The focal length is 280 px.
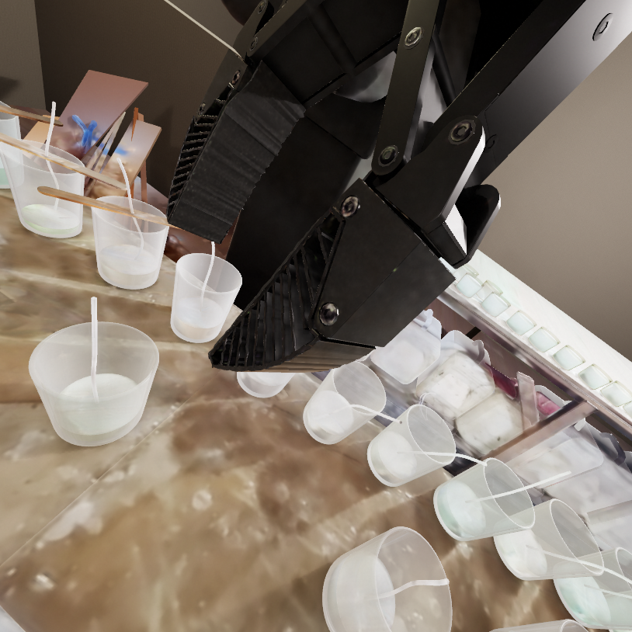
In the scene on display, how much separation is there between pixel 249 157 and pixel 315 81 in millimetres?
39

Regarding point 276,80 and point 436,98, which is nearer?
point 436,98

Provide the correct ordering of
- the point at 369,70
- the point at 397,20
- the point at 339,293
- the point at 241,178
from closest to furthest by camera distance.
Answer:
the point at 339,293, the point at 397,20, the point at 241,178, the point at 369,70

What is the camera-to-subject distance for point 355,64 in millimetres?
105

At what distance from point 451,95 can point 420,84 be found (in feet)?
0.060

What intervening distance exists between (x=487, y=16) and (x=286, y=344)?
0.346 feet

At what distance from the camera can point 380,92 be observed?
0.952 ft

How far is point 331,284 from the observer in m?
0.063

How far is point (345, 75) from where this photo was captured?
10.9 centimetres

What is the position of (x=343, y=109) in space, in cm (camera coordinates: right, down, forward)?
(3.6, -24.1, 34.2)

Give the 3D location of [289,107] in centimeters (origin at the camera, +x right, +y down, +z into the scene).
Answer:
(-1.0, -8.4, 12.0)

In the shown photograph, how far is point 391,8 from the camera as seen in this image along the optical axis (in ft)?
0.290

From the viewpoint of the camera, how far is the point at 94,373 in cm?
17.6

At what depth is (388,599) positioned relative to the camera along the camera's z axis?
0.585 ft

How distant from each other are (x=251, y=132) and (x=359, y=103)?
0.281 metres

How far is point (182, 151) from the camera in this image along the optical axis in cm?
13.5

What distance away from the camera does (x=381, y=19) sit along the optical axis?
9.1cm

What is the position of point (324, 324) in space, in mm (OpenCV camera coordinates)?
(2, 3, 64)

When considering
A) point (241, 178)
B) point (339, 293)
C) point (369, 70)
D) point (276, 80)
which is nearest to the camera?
point (339, 293)

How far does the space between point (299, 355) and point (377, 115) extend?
0.364 m

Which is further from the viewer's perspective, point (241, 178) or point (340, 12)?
point (241, 178)

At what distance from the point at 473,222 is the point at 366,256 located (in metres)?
0.032

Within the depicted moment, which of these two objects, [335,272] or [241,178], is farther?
[241,178]
